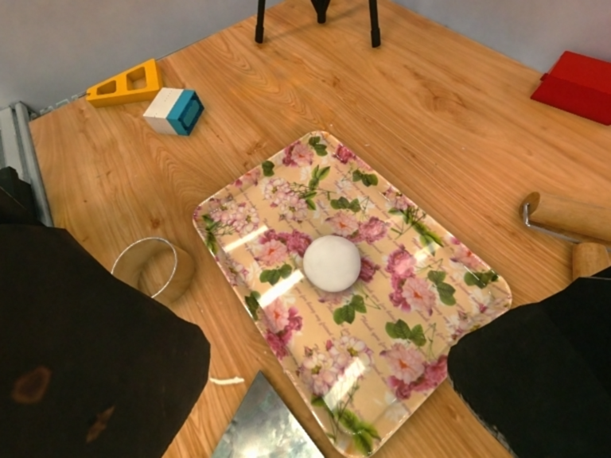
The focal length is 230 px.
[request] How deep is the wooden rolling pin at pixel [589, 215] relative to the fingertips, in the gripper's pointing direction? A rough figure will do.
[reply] about 15 centimeters
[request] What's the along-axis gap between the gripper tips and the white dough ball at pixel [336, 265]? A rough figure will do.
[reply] about 14 centimeters
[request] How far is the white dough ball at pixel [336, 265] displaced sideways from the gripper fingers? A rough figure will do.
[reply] right 2 centimeters
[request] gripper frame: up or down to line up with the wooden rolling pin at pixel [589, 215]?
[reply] up
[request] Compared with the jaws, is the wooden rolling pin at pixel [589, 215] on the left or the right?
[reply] right
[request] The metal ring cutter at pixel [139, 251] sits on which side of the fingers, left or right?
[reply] left
